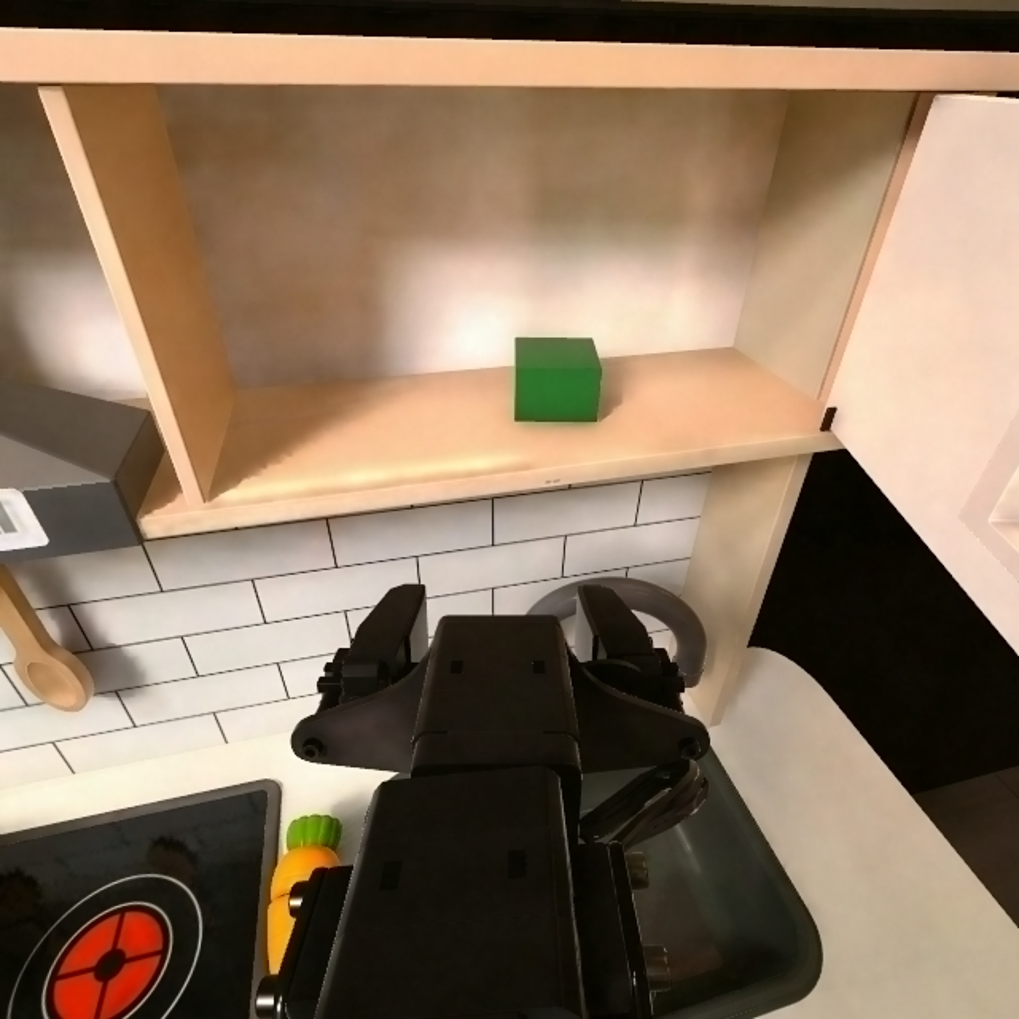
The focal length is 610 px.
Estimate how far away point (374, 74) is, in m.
0.159
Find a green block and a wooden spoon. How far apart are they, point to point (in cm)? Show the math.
Green block: at (554, 365), depth ≈ 26.1 cm
Wooden spoon: at (29, 640), depth ≈ 31.9 cm
Difference in the image plane ≈ 30.3 cm
Depth difference = 31.9 - 26.1 = 5.8 cm
Distance = √(difference in the image plane² + depth difference²) = √(30.3² + 5.8²) = 30.9 cm
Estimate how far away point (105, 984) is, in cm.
31.5
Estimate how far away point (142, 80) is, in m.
0.149
